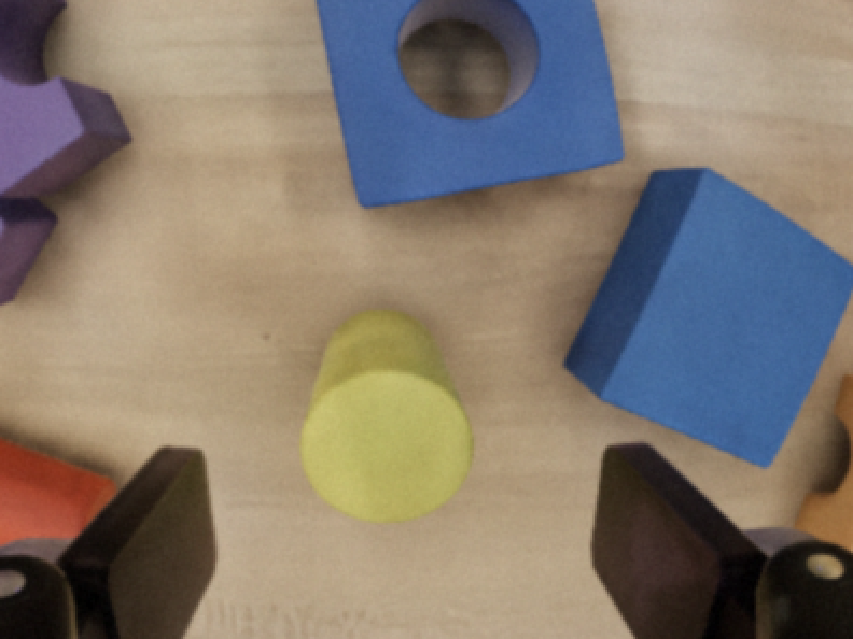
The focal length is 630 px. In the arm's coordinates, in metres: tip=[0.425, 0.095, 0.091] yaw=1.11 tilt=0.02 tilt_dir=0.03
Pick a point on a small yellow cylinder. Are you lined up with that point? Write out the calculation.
Small yellow cylinder: at (382, 384)
Going straight down, the gripper lands at: (397, 416)
Gap right in the image ≈ -0.004 m
Gap up in the image ≈ 0.007 m
Image right, in the arm's axes = (cos(yaw), sin(yaw)) = (cos(1.11), sin(1.11)) = (0.445, 0.896)
Image up, in the arm's axes = (-sin(yaw), cos(yaw)) = (-0.896, 0.445)
Move = gap right * image right + gap up * image up = -0.004 * (0.445, 0.896) + 0.007 * (-0.896, 0.445) = (-0.008, 0.000) m
Target = tip + move = (0.425, 0.095) + (-0.008, 0.000) = (0.417, 0.095) m
Distance to move = sqrt((-0.008)^2 + 0.000^2) = 0.008 m
Lined up (within 0.02 m)? 0.008 < 0.02, so yes
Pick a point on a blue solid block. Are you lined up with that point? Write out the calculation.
Blue solid block: at (696, 302)
Going straight down, the gripper lands at: (397, 416)
Gap right in the image ≈ 0.089 m
Gap up in the image ≈ 0.016 m
Image right, in the arm's axes = (cos(yaw), sin(yaw)) = (cos(1.11), sin(1.11)) = (0.445, 0.896)
Image up, in the arm's axes = (-sin(yaw), cos(yaw)) = (-0.896, 0.445)
Move = gap right * image right + gap up * image up = 0.089 * (0.445, 0.896) + 0.016 * (-0.896, 0.445) = (0.025, 0.087) m
Target = tip + move = (0.425, 0.095) + (0.025, 0.087) = (0.450, 0.182) m
Distance to move = sqrt(0.025^2 + 0.087^2) = 0.091 m
Lined up (within 0.02 m)? 0.091 >= 0.02, so no
